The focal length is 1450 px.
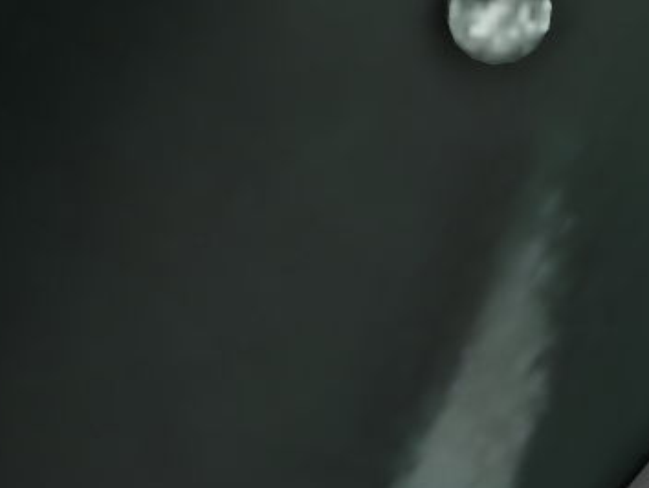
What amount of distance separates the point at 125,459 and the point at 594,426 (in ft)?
0.137

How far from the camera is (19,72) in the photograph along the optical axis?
0.378ft

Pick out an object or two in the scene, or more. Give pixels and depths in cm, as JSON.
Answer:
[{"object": "motor", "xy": [506, 21], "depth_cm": 11.2}]

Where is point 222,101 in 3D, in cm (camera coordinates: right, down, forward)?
(-0.8, -1.1, 11.7)

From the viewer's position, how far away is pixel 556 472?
0.430 feet

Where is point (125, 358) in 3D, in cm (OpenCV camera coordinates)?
(-1.7, 1.0, 12.5)

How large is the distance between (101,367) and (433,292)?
2.9 centimetres

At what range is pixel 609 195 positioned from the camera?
0.397ft

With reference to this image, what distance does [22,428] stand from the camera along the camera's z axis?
0.128m

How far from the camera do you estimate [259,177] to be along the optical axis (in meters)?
0.119

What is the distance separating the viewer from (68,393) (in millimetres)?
126

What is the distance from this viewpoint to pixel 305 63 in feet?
0.380

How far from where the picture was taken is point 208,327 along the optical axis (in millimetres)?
124

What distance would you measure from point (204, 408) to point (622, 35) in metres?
0.048

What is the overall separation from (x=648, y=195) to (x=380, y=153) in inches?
0.89
